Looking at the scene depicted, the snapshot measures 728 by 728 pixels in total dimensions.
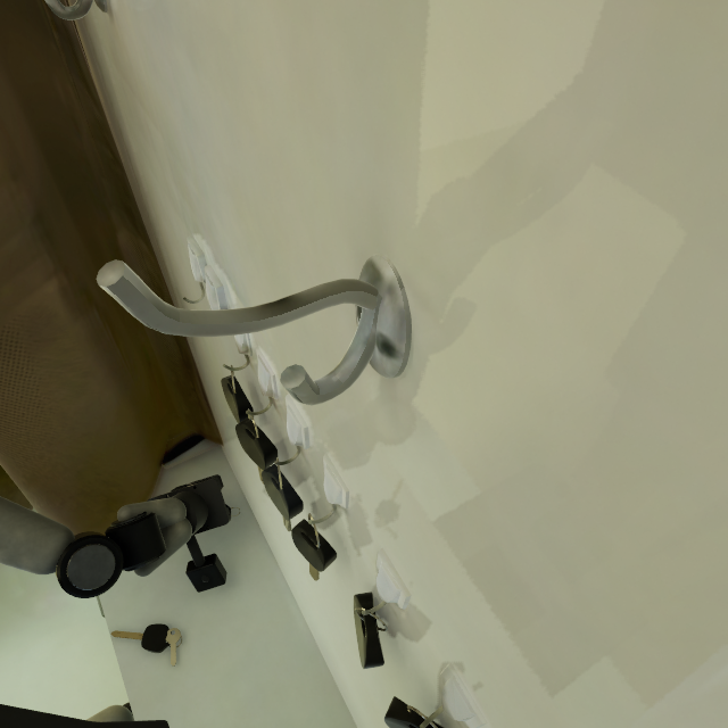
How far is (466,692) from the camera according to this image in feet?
0.716

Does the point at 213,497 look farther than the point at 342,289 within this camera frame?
Yes

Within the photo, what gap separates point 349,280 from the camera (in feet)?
0.447

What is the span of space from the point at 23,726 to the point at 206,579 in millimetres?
614

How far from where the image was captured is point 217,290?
0.353 meters

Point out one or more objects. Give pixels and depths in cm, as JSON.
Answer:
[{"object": "silver coat hook", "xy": [379, 327], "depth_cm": 14.8}, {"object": "wide black key", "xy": [367, 646], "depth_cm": 28.5}]

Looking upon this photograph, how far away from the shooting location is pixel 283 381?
0.149m

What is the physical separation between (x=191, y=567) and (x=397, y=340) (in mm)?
701

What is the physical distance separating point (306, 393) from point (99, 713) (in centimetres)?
137.7

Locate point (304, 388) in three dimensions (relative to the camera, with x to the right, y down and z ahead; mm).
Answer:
(-16, 7, 150)

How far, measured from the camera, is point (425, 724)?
0.805 feet

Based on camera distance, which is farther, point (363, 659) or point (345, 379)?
point (363, 659)

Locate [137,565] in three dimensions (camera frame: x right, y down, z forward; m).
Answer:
(-0.260, 0.231, 0.631)

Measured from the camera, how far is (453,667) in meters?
0.223

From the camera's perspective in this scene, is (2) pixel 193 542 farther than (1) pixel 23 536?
Yes

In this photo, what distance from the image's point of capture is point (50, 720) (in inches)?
6.81

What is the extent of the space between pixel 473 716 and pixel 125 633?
26.37 inches

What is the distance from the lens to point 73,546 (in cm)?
57.9
